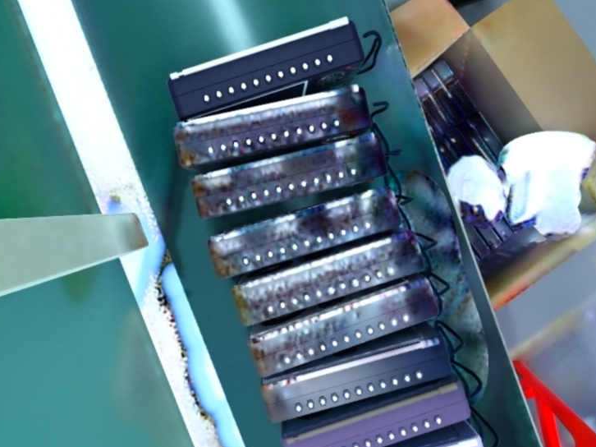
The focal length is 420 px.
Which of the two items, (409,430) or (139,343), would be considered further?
(139,343)

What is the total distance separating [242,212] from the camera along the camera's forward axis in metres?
0.409

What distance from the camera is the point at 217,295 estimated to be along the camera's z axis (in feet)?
1.350

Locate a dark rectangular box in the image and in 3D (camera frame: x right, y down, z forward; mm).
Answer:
(445,121), at (354, -245, 1008)

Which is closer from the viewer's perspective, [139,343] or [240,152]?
[240,152]

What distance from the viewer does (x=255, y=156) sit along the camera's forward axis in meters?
0.352

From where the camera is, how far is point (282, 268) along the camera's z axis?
35.6cm

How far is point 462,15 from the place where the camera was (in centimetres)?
110.7

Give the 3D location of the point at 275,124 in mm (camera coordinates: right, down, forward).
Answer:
(-18, -78, 330)

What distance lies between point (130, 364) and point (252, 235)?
0.668ft

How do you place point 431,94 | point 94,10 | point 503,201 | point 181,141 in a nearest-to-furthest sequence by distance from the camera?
point 181,141, point 94,10, point 503,201, point 431,94

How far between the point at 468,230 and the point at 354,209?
781 mm

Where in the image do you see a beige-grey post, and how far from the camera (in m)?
(48, 246), 0.238 m

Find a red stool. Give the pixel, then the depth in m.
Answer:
(589, 440), 0.835 m

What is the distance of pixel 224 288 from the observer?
0.412 metres

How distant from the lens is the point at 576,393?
3.832ft

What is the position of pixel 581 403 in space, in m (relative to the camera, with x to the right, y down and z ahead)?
(0.786, 0.500, 1.170)

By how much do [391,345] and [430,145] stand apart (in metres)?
0.197

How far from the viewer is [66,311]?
1.351 feet

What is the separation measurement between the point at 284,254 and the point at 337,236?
0.148 ft
